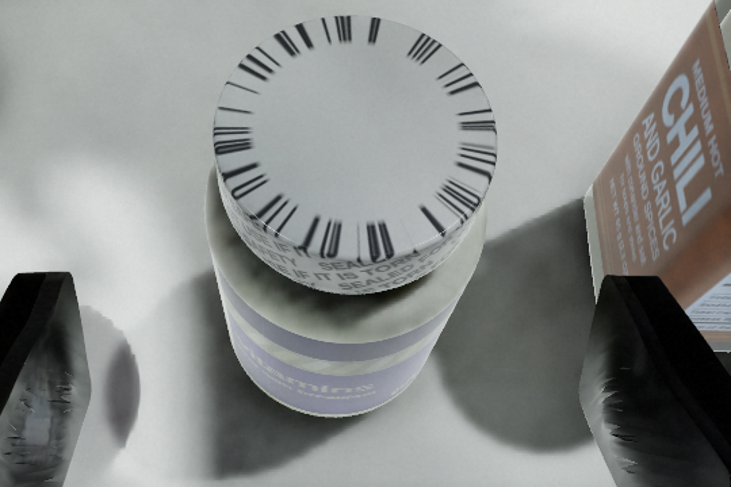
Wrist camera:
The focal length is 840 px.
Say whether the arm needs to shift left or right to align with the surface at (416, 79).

right

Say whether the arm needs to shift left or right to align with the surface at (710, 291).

right

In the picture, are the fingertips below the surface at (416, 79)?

yes

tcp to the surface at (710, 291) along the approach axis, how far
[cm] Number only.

2.7

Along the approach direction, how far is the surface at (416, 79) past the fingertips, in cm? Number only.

1.6

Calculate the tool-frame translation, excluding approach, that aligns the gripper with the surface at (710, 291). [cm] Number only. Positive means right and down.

(7.0, 1.7)

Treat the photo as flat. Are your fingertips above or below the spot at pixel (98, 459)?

above

